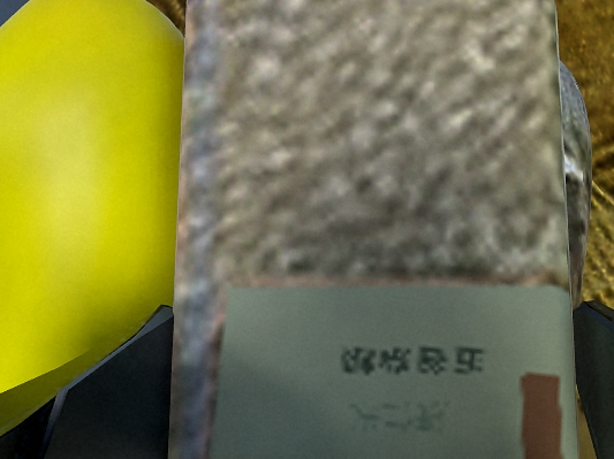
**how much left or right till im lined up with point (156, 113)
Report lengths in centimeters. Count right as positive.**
-5.0

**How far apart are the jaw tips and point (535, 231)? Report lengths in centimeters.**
3.7

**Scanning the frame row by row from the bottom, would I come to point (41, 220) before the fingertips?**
no

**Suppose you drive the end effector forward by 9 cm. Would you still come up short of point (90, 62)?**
no

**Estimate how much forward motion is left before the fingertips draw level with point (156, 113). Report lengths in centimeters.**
3.9

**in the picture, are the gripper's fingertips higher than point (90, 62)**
no

